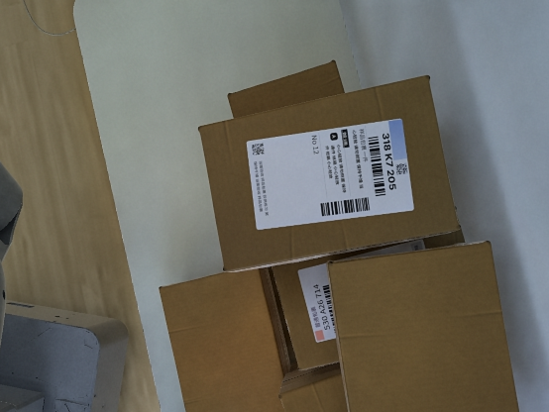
the brown cardboard parcel at (298, 158) tip-to-tip length ... 0.19 metres.
the brown cardboard parcel at (298, 158) real width ... 0.13 metres.
